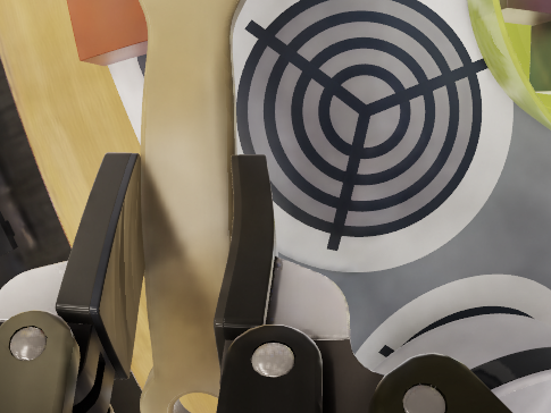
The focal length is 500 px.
Q1. how far away is the point at (124, 279) from the camera in this shot
A1. 8.1 centimetres

Q2. Estimate the camera's range to the point at (17, 300).
A2. 6.9 centimetres

Q3. please estimate depth for the point at (203, 137)
A3. 9.2 centimetres

Q4. Hey, which is nearer the camera, the point at (206, 146) or the point at (75, 305)?
A4. the point at (75, 305)

Q5. Guess how far the point at (274, 275) is from the lens.
A5. 7.5 centimetres

Q6. Give me the range from the camera to the point at (167, 8).
A6. 8.6 centimetres

Q7. The point at (206, 146) from the point at (167, 8), distance?
A7. 2.7 centimetres

